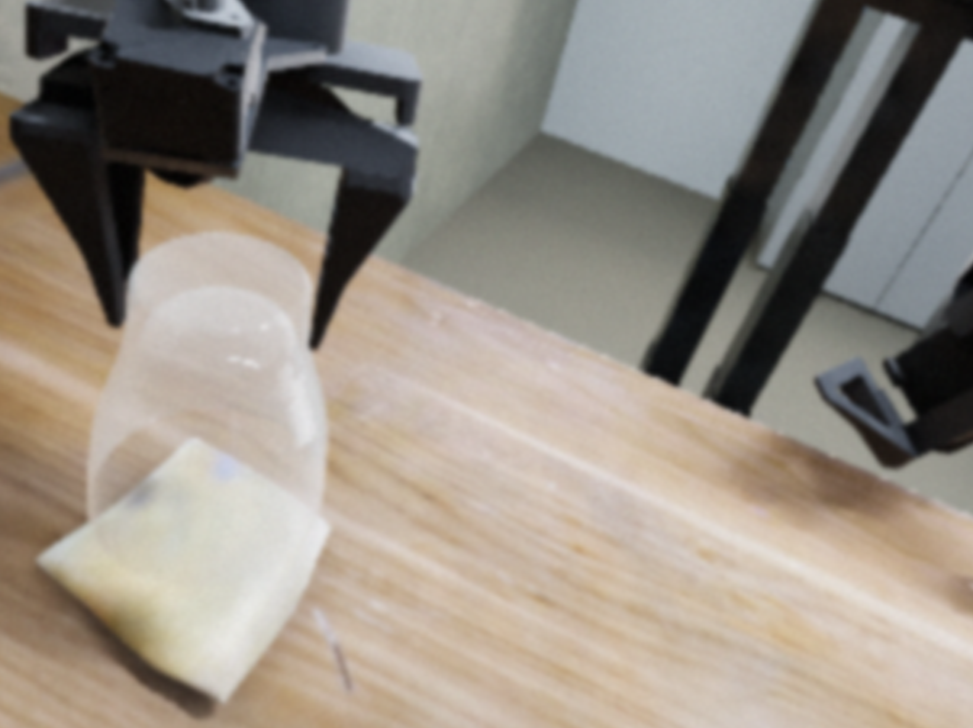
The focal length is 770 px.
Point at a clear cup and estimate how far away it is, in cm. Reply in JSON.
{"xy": [188, 391], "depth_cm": 24.3}
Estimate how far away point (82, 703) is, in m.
0.279
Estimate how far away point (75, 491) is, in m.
0.349
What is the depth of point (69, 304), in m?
0.447
